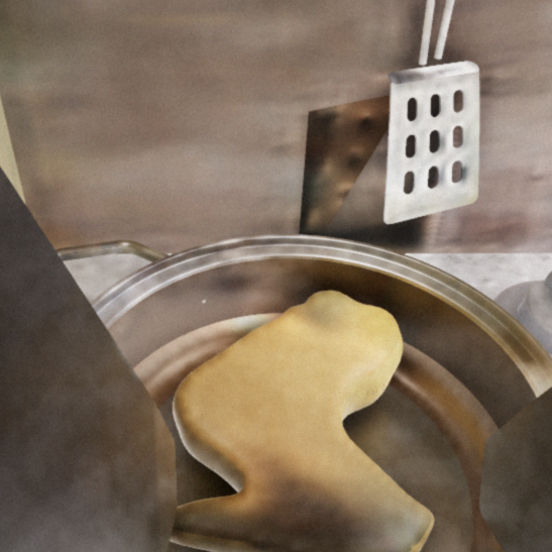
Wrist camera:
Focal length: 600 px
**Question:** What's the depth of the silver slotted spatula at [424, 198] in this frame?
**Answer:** 7.2 inches

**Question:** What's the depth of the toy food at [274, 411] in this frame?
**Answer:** 4.6 inches

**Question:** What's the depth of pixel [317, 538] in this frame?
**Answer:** 4.0 inches

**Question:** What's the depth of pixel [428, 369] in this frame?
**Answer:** 5.7 inches

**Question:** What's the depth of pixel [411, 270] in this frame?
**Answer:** 5.5 inches

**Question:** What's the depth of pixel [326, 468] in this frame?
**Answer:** 4.3 inches

